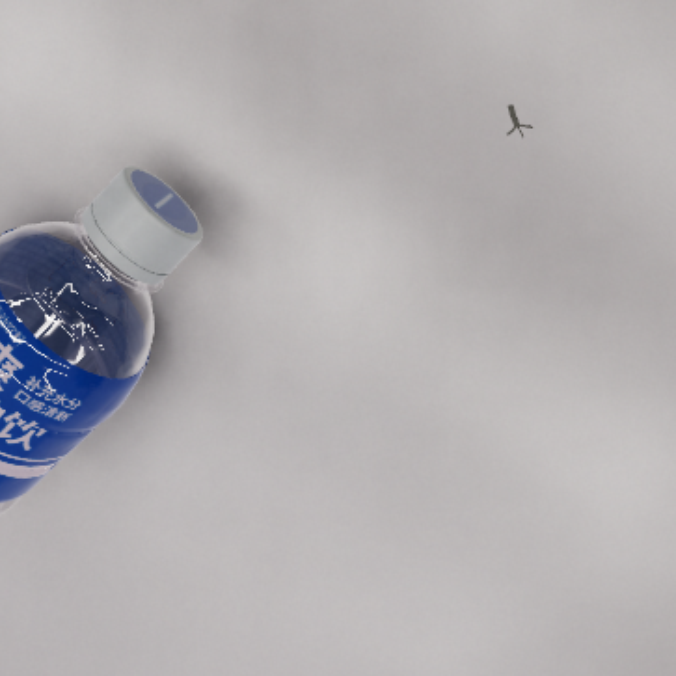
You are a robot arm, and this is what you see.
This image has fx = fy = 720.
(1) Give me the range from the camera to point (x=669, y=138). (Unit: centimetres) Round it.
Solution: 21 cm
(2) Roughly how far is point (x=587, y=131) from point (x=652, y=380) in the actual scene (centimetres)? Round it.
Solution: 8 cm
(3) Estimate how far from the lens point (x=587, y=131) is. (Unit: centimetres) Round it.
Solution: 21 cm
(4) How much distance separates the camera from point (x=652, y=380) (centimetres)? Round it.
Solution: 23 cm
(5) ok so point (x=604, y=125) and point (x=650, y=580), which one is further away from the camera in this shot
Solution: point (x=650, y=580)
(6) How far does point (x=330, y=86) lie from the point of view of this shot (centimetres)? Round it.
Solution: 21 cm
